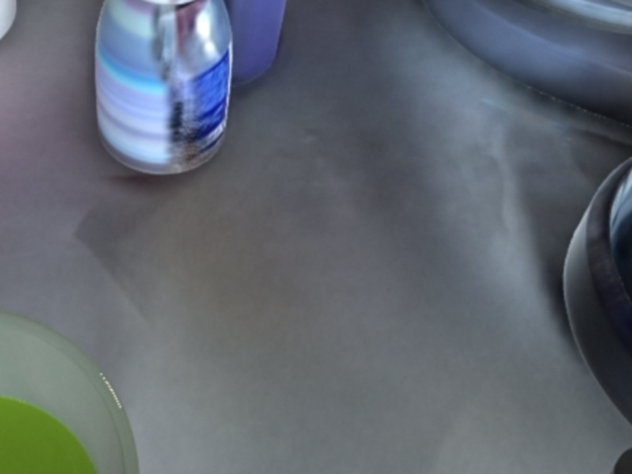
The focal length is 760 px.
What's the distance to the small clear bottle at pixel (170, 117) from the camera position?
around 20 centimeters
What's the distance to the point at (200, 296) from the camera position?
around 21 centimeters
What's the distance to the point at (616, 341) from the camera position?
around 19 centimeters
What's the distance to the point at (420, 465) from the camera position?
around 19 centimeters
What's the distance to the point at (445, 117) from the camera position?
around 26 centimeters
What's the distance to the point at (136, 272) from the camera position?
around 21 centimeters
